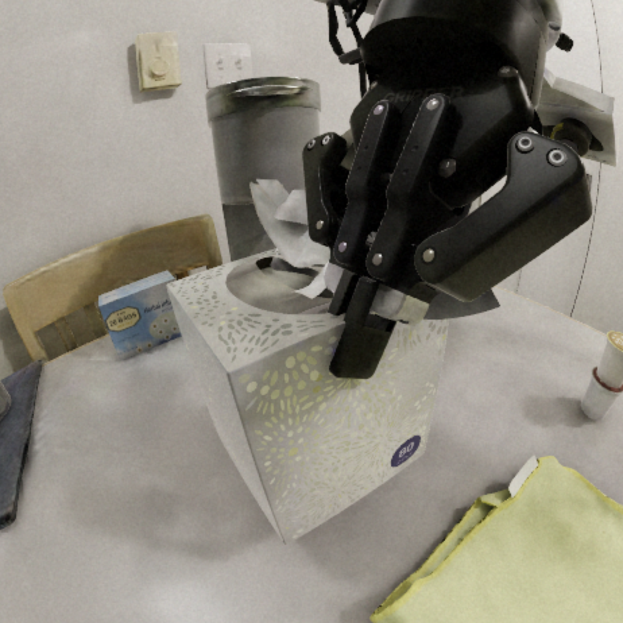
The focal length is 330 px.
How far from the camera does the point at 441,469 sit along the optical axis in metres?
0.243

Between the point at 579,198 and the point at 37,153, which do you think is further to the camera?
the point at 37,153

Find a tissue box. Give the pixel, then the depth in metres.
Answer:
(289,434), 0.120 metres

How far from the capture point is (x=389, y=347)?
0.135m

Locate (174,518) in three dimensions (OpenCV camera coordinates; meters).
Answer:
(-0.110, 0.163, 0.210)

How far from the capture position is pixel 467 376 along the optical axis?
34.8 centimetres

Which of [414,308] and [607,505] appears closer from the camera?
[414,308]

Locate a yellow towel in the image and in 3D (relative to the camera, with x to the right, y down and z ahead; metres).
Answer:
(544, 558), at (0.172, 0.169, 0.147)

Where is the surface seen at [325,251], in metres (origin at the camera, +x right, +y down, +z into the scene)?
(0.007, -0.031, 0.168)

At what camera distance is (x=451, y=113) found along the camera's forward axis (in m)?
0.089

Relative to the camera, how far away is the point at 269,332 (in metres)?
0.115

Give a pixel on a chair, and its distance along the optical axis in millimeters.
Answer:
(177, 256), 591 millimeters

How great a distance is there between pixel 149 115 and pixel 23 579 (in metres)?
0.724

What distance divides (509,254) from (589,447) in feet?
1.018

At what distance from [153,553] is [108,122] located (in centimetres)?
67.1

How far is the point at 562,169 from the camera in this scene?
62mm

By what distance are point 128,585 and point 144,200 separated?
0.632 metres

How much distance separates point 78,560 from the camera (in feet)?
0.532

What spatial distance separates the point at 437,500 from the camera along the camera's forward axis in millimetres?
217

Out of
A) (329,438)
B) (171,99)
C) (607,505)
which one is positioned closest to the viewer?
(329,438)
